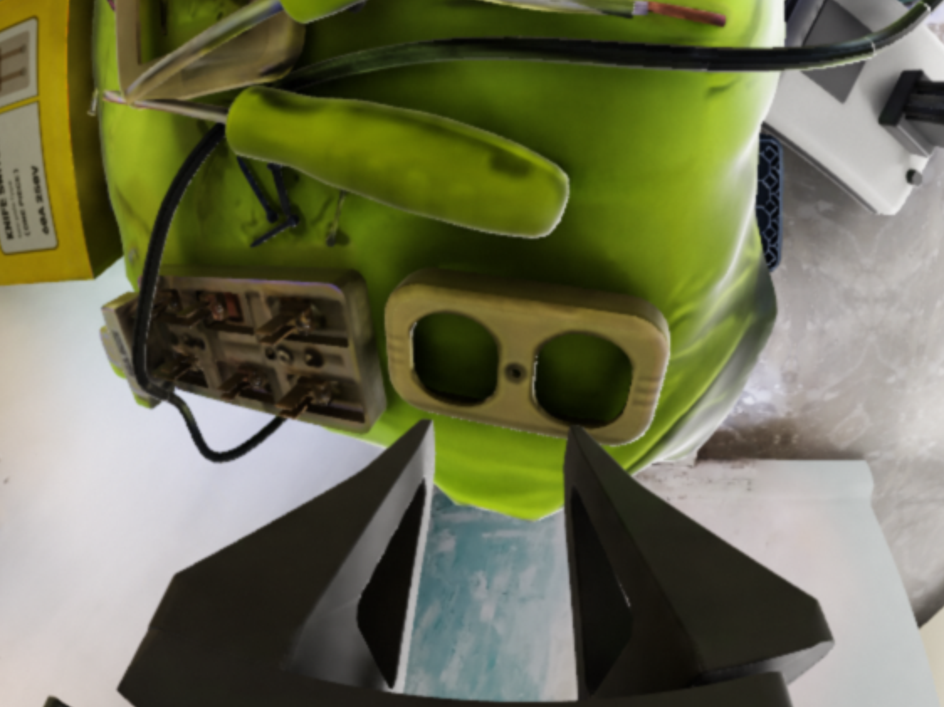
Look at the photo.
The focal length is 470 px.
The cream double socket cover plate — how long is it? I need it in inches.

Judging from the image, the cream double socket cover plate is about 3.3 inches long.

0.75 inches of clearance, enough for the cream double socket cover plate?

No

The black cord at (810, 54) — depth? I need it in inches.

From the viewpoint of this photo, the black cord at (810, 54) is 3.3 inches away.

